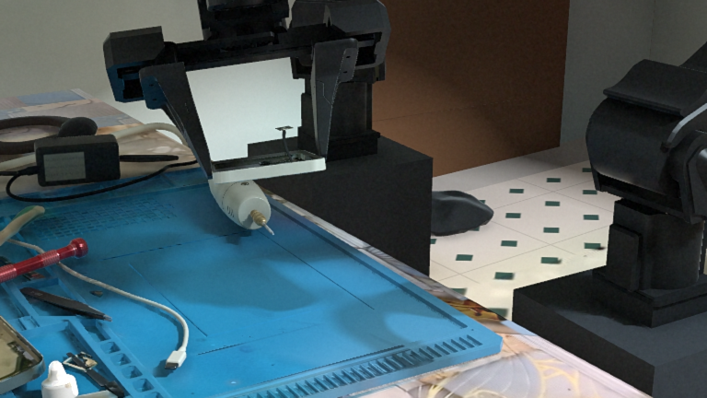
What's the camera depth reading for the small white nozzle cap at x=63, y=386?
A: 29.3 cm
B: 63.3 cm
B
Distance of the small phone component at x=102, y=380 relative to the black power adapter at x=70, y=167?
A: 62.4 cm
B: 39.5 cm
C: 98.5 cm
B
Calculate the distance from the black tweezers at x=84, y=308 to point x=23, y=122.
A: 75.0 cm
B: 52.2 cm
B
